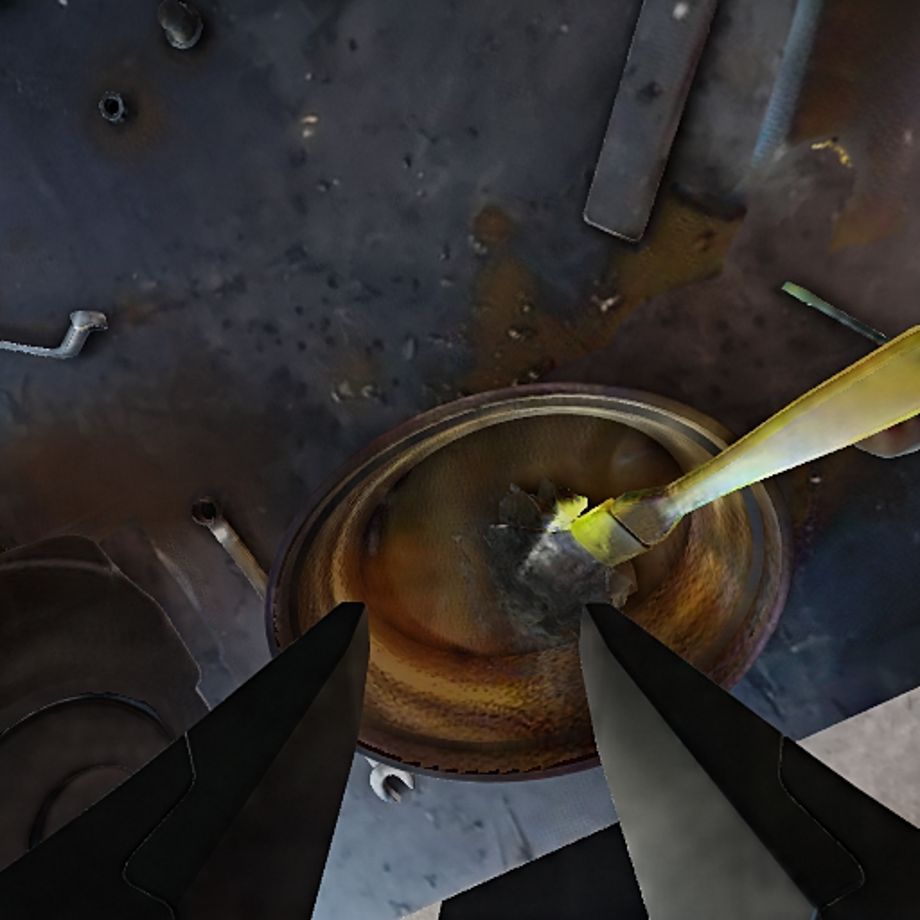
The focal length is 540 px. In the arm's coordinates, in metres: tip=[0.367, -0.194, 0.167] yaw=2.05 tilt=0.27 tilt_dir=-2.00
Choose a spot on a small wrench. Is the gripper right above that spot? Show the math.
Small wrench: pixel (220, 529)
Where the gripper would land: (519, 486)
Gap right in the picture ≈ -0.137 m
Gap up in the picture ≈ -0.025 m
Picture right, in the arm's axes = (cos(yaw), sin(yaw)) = (cos(2.05), sin(2.05)) = (-0.461, 0.887)
Picture up, in the arm's axes = (-sin(yaw), cos(yaw)) = (-0.887, -0.461)
Move = gap right * picture right + gap up * picture up = -0.137 * (-0.461, 0.887) + (-0.025) * (-0.887, -0.461) = (0.085, -0.110) m
New position = tip + move = (0.367, -0.194) + (0.085, -0.110) = (0.452, -0.304) m
Length of the move = sqrt(0.085^2 + (-0.110)^2) = 0.139 m
Lined up (within 0.02 m)? 0.139 >= 0.02, so no
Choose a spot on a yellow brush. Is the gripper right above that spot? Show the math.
Yellow brush: pixel (541, 530)
Where the gripper would land: (519, 486)
Gap right in the picture ≈ 0.009 m
Gap up in the picture ≈ -0.015 m
Picture right, in the arm's axes = (cos(yaw), sin(yaw)) = (cos(2.05), sin(2.05)) = (-0.461, 0.887)
Picture up, in the arm's axes = (-sin(yaw), cos(yaw)) = (-0.887, -0.461)
Move = gap right * picture right + gap up * picture up = 0.009 * (-0.461, 0.887) + (-0.015) * (-0.887, -0.461) = (0.009, 0.015) m
New position = tip + move = (0.367, -0.194) + (0.009, 0.015) = (0.376, -0.179) m
Length of the move = sqrt(0.009^2 + 0.015^2) = 0.017 m
Lined up (within 0.02 m)? 0.017 < 0.02, so yes
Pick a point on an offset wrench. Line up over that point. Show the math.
Offset wrench: pixel (92, 318)
Where the gripper would land: (519, 486)
Gap right in the picture ≈ -0.189 m
Gap up in the picture ≈ 0.069 m
Picture right, in the arm's axes = (cos(yaw), sin(yaw)) = (cos(2.05), sin(2.05)) = (-0.461, 0.887)
Picture up, in the arm's axes = (-sin(yaw), cos(yaw)) = (-0.887, -0.461)
Move = gap right * picture right + gap up * picture up = -0.189 * (-0.461, 0.887) + 0.069 * (-0.887, -0.461) = (0.026, -0.199) m
New position = tip + move = (0.367, -0.194) + (0.026, -0.199) = (0.393, -0.393) m
Length of the move = sqrt(0.026^2 + (-0.199)^2) = 0.201 m
Lined up already (within 0.02 m)? 0.201 >= 0.02, so no
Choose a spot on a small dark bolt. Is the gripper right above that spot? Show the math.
Small dark bolt: pixel (180, 18)
Where the gripper would land: (519, 486)
Gap right in the picture ≈ -0.137 m
Gap up in the picture ≈ 0.184 m
Picture right, in the arm's axes = (cos(yaw), sin(yaw)) = (cos(2.05), sin(2.05)) = (-0.461, 0.887)
Picture up, in the arm's axes = (-sin(yaw), cos(yaw)) = (-0.887, -0.461)
Move = gap right * picture right + gap up * picture up = -0.137 * (-0.461, 0.887) + 0.184 * (-0.887, -0.461) = (-0.100, -0.206) m
New position = tip + move = (0.367, -0.194) + (-0.100, -0.206) = (0.267, -0.400) m
Length of the move = sqrt((-0.100)^2 + (-0.206)^2) = 0.229 m
Lined up (within 0.02 m)? 0.229 >= 0.02, so no
